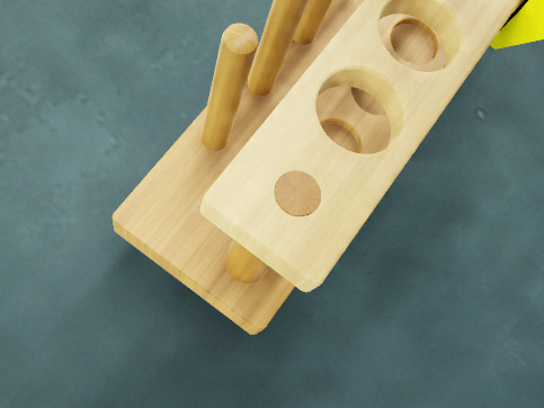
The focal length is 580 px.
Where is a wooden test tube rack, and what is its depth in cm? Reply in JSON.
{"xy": [285, 193], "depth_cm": 13.6}
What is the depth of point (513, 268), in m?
0.28
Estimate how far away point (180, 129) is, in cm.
26.1
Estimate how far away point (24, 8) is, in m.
0.26
